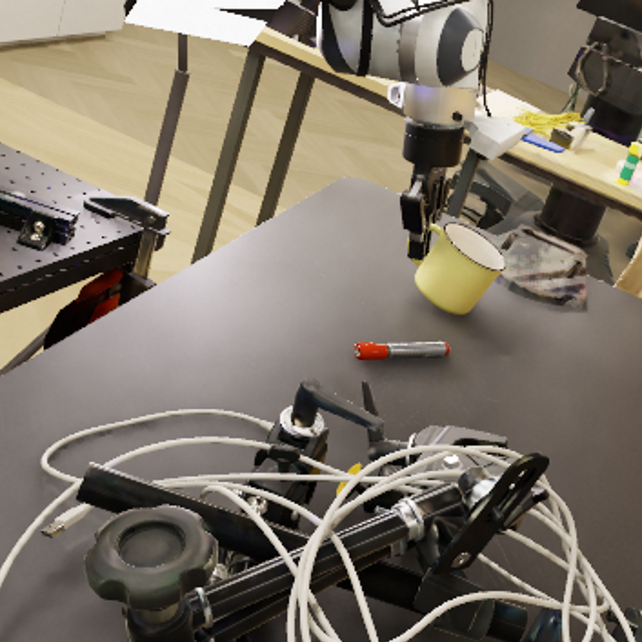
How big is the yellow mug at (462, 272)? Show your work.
Real size ≈ 8.9 cm
Endpoints: (431, 247), (485, 291)
Apparent size = √((485 − 431)² + (291 − 247)²) = 70 px
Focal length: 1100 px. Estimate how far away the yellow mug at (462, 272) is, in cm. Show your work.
Depth = focal length × real size / apparent size = 1100 × 8.9 / 70 = 139.9 cm
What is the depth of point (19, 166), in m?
1.37
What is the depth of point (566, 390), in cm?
134.2
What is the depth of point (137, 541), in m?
0.63
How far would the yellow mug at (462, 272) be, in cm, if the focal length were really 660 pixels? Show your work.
Depth = focal length × real size / apparent size = 660 × 8.9 / 70 = 83.9 cm
